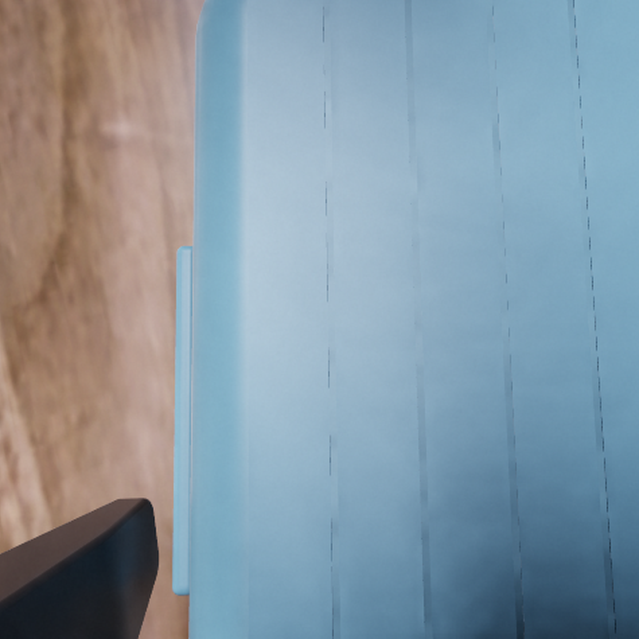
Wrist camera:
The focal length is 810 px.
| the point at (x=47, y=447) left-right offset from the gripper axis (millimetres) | 69 to the left |
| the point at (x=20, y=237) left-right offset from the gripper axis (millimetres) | 76 to the left |
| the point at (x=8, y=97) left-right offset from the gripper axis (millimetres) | 80 to the left |
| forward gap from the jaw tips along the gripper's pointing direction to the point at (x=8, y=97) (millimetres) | 53 |
